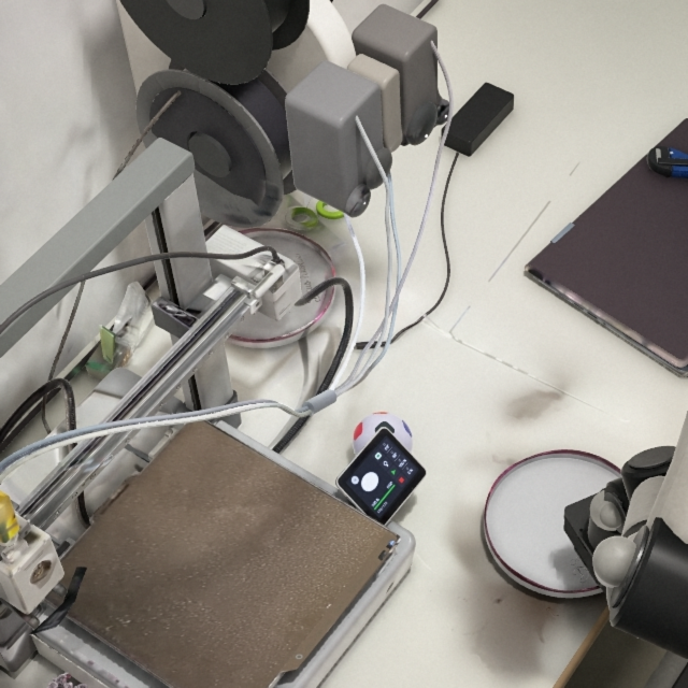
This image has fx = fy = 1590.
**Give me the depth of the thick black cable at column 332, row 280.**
The depth is 5.7 feet.

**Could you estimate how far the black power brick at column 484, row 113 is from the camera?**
That's 6.7 feet.

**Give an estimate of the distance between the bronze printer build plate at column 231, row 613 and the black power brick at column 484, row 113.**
2.6 feet or so.

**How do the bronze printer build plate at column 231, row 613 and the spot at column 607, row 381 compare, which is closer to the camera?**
The bronze printer build plate at column 231, row 613, I think.

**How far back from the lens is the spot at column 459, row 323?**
Close to 6.2 feet.

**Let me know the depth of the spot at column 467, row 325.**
Roughly 6.2 feet from the viewpoint.

